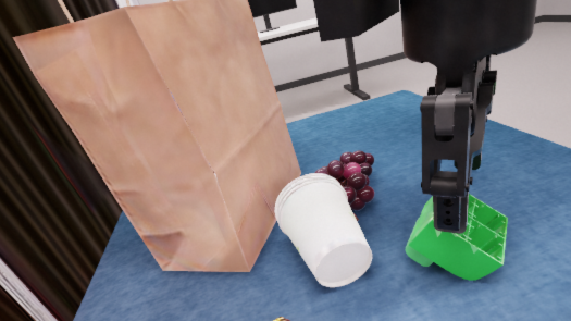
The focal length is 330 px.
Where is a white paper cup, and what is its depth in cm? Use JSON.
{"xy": [305, 207], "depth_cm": 30.4}
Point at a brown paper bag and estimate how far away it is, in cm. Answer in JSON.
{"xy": [173, 209], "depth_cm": 31.9}
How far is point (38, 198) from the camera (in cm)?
65.2
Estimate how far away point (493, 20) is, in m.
0.17
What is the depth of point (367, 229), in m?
0.36
